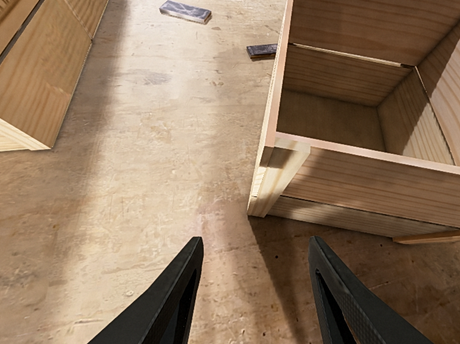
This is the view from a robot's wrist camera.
Say how far the tool tip is from the wooden box @ (395, 174). Measure in cm.
=> 11.7 cm
Say how far the tool tip is from point (2, 301). Measure in cm.
=> 39.4 cm
Say how far the tool tip is from point (292, 140). Measure in cm.
=> 6.8 cm
Say how far the tool tip is from point (302, 259). Measure in cm.
=> 24.2 cm
